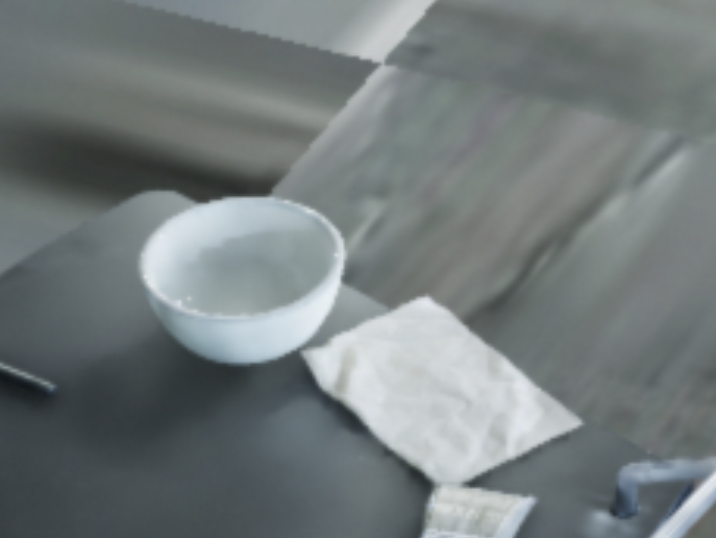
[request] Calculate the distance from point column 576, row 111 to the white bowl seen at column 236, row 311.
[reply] 1.43 m.
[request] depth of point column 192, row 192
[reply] 4.54 m.
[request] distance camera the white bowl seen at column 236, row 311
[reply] 3.21 m.
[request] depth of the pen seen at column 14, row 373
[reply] 3.17 m.
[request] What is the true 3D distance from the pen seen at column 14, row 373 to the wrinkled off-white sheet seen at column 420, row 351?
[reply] 0.26 m.
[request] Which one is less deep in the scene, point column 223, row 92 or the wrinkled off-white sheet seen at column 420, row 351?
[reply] The wrinkled off-white sheet seen at column 420, row 351.
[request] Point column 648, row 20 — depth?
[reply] 4.71 m.
